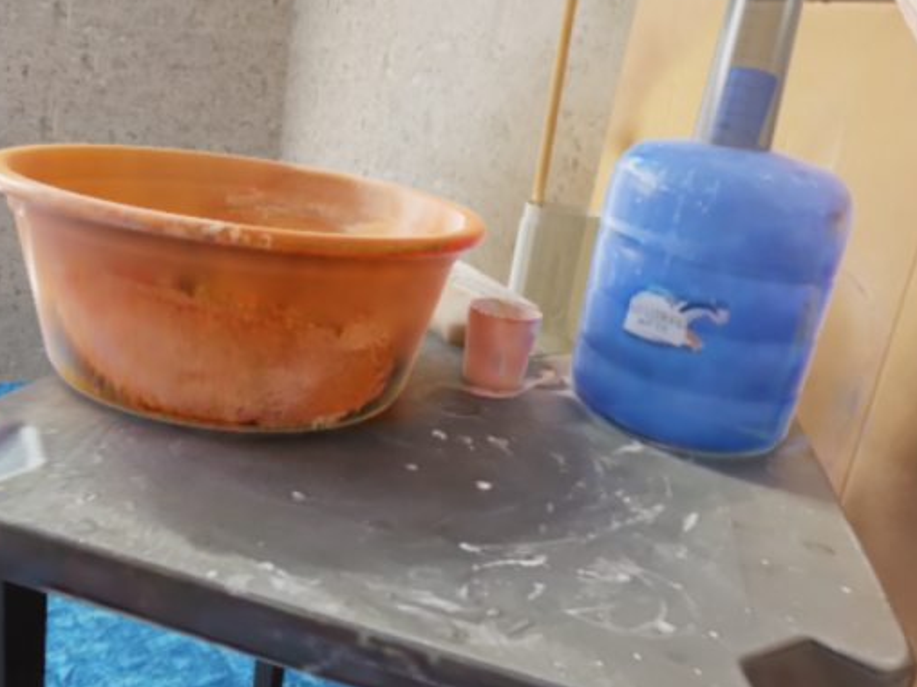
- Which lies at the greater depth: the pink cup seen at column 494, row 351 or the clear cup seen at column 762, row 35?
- The pink cup.
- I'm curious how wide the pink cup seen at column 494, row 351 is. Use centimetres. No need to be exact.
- 7 cm.
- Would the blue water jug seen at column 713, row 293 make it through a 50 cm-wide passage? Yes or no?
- Yes.
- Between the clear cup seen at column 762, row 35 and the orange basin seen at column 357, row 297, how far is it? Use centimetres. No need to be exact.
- 45 cm.
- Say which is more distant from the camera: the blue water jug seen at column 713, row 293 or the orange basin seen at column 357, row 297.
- The blue water jug.
